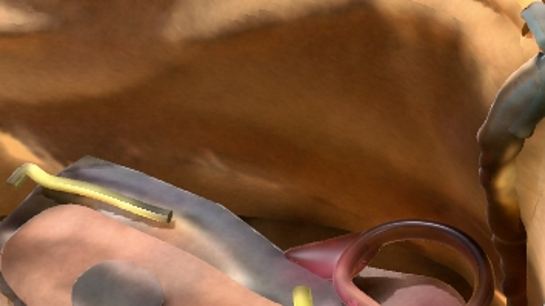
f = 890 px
Query: What's the distance to point (259, 149) from the camera position, in centimeters? Roughly is fine.
Result: 31
Query: distance camera point (265, 205)
Measure in centimeters. Roughly is fine.
Result: 34
Query: Distance, the red handled scissors @ (339, 263) to point (397, 153), in centimeters? Roughly is fine.
Result: 4
Query: Which is further off, point (498, 2) or the red handled scissors @ (339, 263)?
Result: red handled scissors @ (339, 263)
Query: Please tell me the depth of point (518, 220) as seen from the camera. Measure in centimeters. Roughly is fine.
Result: 21
Query: Say how far point (259, 149) is from point (180, 122). Measure in centimeters. Roughly is fine.
Result: 3
